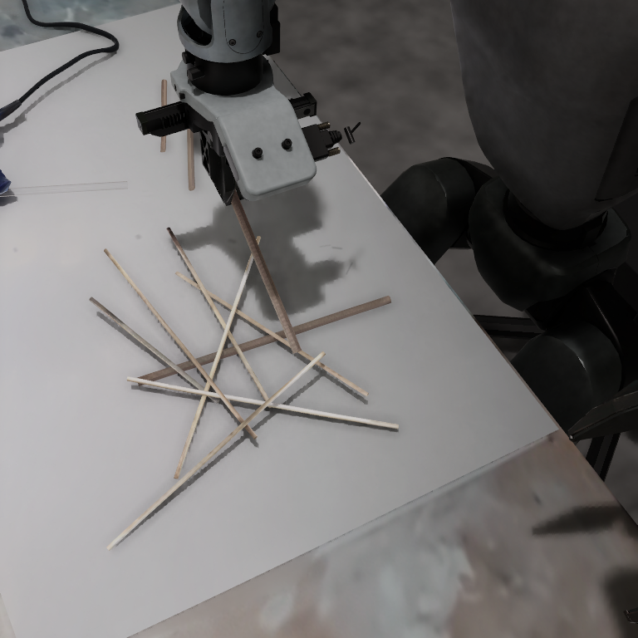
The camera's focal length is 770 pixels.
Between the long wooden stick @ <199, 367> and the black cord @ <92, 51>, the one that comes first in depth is the long wooden stick.
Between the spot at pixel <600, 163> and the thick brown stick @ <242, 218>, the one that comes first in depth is the spot at pixel <600, 163>.
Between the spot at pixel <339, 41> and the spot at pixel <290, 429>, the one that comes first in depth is the spot at pixel <290, 429>.
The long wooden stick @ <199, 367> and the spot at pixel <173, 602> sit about 6.5 in from each other.
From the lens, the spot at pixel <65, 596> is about 19.0 in away.
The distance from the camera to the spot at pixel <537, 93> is 18.8 in.
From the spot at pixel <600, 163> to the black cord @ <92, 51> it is 20.4 in.
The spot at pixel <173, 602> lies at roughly 19.0 in from the camera.
